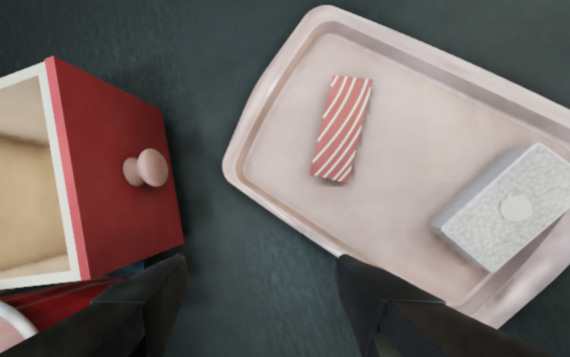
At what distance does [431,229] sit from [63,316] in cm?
23.5

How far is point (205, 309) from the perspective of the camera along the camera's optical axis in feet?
0.665

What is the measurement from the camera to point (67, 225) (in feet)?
0.369

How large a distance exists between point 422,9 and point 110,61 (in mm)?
260

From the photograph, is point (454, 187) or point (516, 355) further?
point (454, 187)

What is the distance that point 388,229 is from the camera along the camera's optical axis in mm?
187

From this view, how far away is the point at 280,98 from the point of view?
0.202 meters

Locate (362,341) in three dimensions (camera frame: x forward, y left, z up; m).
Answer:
(0.069, -0.021, -0.046)

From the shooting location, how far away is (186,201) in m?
0.210

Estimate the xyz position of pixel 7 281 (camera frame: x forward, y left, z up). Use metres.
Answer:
(0.116, 0.154, -0.057)

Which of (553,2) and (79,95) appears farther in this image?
(553,2)

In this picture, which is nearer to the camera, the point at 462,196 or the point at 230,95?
the point at 462,196

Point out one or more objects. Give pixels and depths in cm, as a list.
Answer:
- white block (513, 189): 15.9 cm

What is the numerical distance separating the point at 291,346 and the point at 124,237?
0.153 metres

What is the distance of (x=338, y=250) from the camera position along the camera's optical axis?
0.180 meters

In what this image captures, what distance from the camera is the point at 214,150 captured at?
8.23 inches

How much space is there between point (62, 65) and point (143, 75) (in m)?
0.107

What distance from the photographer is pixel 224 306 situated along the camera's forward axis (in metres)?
0.201
